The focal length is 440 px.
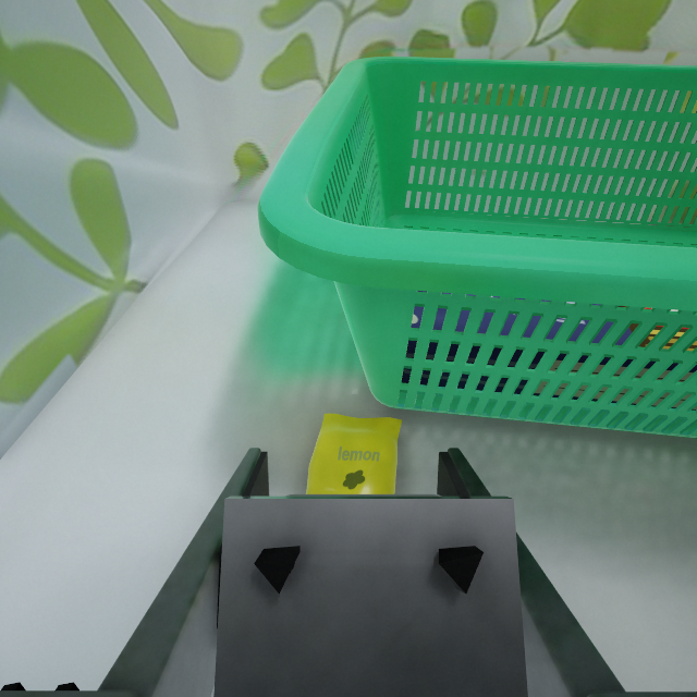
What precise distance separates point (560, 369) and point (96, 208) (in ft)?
0.782

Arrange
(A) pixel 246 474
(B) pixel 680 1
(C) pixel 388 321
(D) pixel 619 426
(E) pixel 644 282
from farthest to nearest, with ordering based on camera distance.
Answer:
(B) pixel 680 1 > (D) pixel 619 426 > (C) pixel 388 321 > (A) pixel 246 474 > (E) pixel 644 282

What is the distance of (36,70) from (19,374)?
13.3 centimetres

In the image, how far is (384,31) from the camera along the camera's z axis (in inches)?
11.64

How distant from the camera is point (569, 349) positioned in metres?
0.153

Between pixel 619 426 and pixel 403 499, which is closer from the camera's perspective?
pixel 403 499

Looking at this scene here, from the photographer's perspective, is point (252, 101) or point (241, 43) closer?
point (241, 43)

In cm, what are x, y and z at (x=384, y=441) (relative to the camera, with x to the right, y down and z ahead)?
(1.5, 3.8, 18.1)

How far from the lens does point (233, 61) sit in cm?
31.1

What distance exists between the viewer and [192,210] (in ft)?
1.064

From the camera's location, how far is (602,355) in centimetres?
15.3

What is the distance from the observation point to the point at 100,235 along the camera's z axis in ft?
0.786

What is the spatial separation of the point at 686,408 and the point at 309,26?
31.1cm

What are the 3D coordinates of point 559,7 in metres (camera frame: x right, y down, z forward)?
(0.133, -0.215, 0.279)

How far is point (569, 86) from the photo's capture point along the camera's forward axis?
1.003 feet

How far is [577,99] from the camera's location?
12.21 inches

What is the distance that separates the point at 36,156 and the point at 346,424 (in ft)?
0.598
